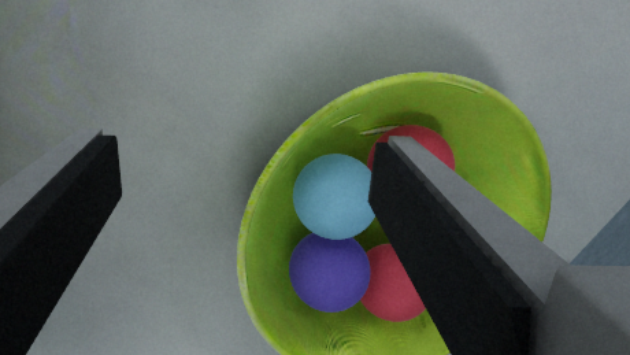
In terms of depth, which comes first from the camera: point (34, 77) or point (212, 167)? point (34, 77)
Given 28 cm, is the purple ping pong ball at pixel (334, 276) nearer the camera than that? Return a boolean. true
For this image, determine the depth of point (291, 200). 22.4 cm
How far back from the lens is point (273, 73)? 20.3 cm
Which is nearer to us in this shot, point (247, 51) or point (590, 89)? point (247, 51)
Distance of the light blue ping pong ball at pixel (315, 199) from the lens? 19.1 cm
